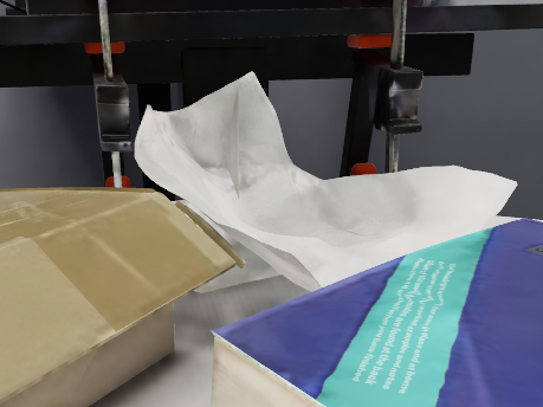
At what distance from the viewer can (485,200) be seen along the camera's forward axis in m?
0.318

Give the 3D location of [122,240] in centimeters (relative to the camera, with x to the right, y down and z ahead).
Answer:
(-4.9, 1.2, 18.0)

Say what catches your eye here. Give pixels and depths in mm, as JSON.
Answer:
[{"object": "crumpled white paper", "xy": [337, 219], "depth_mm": 337}]

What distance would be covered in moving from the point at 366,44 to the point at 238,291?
0.825ft

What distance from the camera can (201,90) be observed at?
1.637ft

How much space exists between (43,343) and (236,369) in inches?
1.99

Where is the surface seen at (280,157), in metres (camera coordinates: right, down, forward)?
(0.005, -0.027, 0.333)

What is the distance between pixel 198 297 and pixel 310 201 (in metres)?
0.100

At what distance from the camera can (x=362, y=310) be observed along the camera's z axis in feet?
0.552

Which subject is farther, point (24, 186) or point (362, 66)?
point (24, 186)

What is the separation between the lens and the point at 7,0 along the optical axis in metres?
1.208

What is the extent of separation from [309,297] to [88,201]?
9.1 cm

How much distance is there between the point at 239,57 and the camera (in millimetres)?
500

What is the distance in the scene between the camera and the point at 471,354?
0.480 feet

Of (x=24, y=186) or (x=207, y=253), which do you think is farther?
(x=24, y=186)

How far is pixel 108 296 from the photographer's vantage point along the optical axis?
0.160 meters

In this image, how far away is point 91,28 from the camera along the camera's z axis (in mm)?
352

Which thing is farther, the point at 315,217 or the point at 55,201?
the point at 315,217
